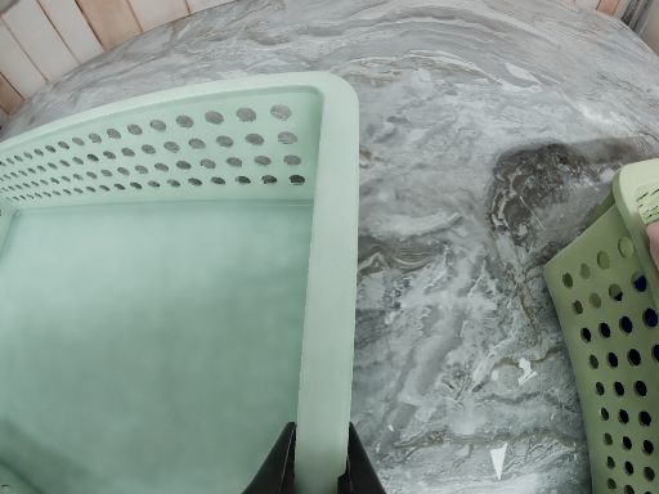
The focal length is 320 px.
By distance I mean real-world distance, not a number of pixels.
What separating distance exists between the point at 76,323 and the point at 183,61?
25.3cm

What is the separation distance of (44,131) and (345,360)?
0.192 meters

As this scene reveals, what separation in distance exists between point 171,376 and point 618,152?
0.364 metres

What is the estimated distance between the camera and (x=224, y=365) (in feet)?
0.484

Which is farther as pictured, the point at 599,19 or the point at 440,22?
the point at 599,19

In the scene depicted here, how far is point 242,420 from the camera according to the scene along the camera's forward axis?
0.449ft

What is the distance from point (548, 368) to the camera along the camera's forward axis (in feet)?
0.440

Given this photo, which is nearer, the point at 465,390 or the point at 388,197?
the point at 465,390

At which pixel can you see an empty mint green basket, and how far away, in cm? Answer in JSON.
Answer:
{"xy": [209, 306], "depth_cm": 15.9}

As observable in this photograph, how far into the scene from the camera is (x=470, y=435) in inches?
5.00

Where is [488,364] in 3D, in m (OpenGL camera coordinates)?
(0.080, -0.060, -0.139)

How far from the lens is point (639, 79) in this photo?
0.225 m

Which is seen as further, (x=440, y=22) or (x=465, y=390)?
(x=440, y=22)

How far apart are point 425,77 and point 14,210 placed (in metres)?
0.390

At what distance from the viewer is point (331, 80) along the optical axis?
10.3 cm

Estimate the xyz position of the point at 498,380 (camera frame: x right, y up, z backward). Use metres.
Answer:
(0.086, -0.068, -0.136)

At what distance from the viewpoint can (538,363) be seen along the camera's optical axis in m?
0.136

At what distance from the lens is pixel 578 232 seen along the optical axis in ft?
0.528
